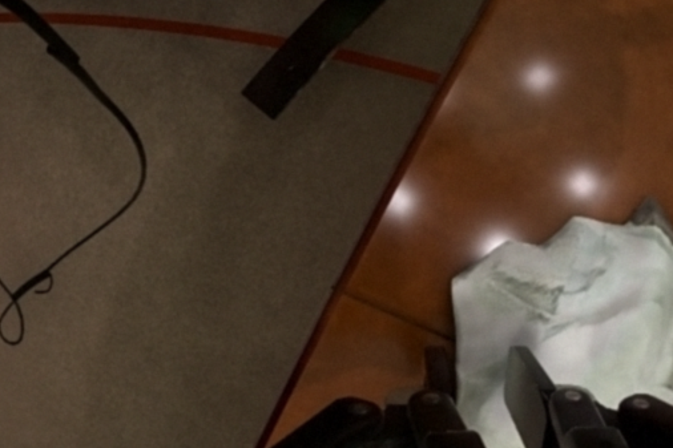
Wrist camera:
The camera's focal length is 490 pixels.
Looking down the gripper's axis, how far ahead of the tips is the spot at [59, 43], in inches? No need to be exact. 3 in
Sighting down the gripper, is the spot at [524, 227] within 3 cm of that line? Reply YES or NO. NO
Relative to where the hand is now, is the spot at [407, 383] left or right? left
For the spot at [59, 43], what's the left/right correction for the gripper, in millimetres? 217 mm to the left
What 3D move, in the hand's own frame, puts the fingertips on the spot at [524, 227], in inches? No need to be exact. 1 in to the right, 2 in up, 1 in forward
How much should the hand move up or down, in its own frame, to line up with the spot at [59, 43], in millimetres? 152 mm up
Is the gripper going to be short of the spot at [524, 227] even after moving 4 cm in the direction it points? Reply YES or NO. NO
